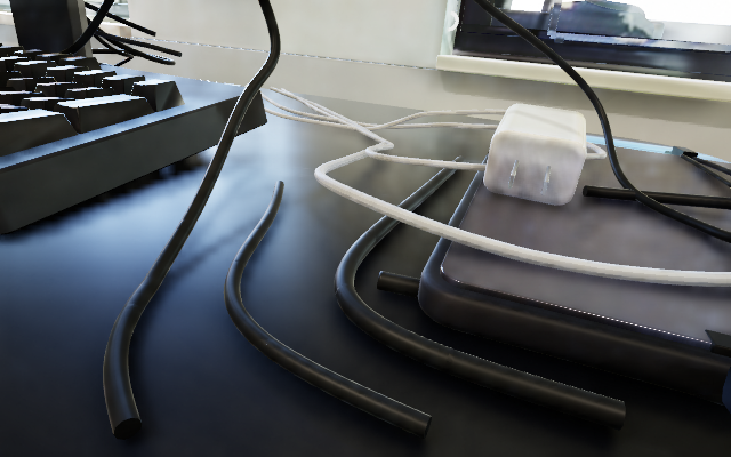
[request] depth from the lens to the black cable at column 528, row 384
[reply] 3.6 in
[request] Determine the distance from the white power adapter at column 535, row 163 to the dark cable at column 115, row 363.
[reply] 6.2 in
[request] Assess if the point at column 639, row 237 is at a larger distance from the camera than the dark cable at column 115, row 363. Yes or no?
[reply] Yes
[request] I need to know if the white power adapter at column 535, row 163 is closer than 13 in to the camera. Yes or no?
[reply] Yes
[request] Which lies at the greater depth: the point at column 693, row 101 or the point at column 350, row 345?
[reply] The point at column 693, row 101
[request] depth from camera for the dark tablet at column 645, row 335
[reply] 4.1 in
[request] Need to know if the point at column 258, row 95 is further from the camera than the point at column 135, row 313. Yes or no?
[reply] Yes
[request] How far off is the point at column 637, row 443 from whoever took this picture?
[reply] 3.5 in
